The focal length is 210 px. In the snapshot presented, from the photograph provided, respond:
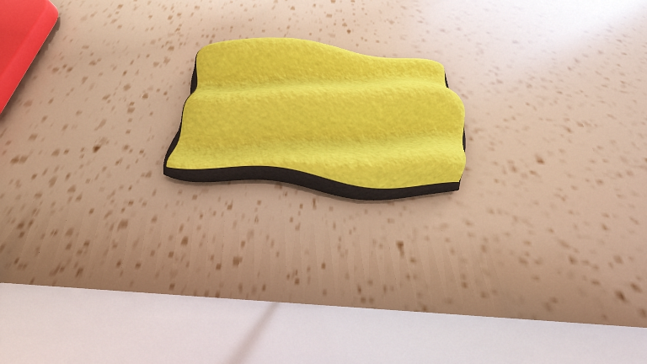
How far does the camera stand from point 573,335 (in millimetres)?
123

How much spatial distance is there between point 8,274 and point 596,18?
668mm

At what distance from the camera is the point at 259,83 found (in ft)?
0.631

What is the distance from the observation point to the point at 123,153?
177 mm

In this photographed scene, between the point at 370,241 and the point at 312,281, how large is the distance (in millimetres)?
55

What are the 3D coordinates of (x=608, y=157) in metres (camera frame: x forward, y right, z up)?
(0.205, 0.285, 0.025)

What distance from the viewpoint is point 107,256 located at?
15.1cm

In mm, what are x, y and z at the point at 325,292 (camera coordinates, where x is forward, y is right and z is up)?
(152, 2, -82)

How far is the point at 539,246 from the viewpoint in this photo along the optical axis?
0.172 metres

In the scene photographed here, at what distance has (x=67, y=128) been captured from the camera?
0.596 ft

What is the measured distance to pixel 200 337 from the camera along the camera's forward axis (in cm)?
8.3

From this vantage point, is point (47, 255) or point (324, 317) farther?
point (47, 255)

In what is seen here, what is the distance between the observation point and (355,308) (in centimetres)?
14.6

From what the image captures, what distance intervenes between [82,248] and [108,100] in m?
0.134

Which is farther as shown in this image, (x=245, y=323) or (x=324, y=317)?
(x=324, y=317)

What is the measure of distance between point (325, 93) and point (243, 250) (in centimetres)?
14.0

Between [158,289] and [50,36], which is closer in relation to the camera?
[158,289]
